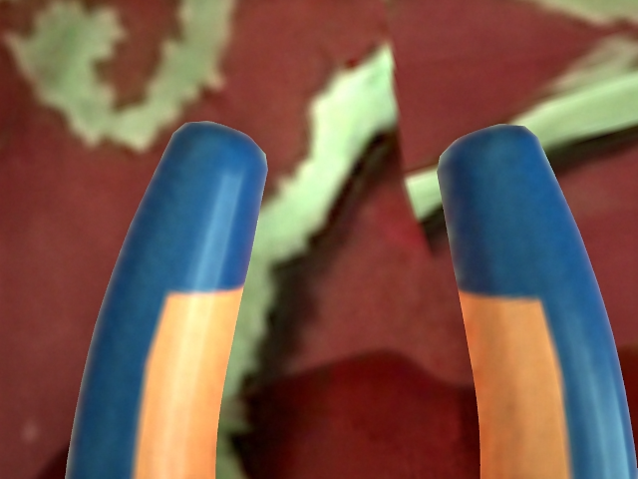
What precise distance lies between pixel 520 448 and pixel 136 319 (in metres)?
0.039

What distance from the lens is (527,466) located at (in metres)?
0.064

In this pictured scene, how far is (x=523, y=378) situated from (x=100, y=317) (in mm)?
41

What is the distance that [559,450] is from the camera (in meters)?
0.062

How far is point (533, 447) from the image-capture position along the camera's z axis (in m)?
0.063

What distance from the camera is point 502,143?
0.064 m

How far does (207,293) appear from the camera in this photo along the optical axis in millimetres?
65

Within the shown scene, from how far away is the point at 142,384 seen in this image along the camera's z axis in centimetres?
6.3

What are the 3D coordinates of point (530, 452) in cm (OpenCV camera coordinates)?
(2.0, 2.0, 6.3)

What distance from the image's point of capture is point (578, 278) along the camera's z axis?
0.063m

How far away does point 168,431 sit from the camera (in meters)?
0.064

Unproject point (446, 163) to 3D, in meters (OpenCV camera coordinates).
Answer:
(0.013, -0.008, 0.069)

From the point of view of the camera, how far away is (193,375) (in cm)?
6.5

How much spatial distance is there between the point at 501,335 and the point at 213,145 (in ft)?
0.109

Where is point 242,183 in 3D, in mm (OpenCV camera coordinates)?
(-8, -6, 67)
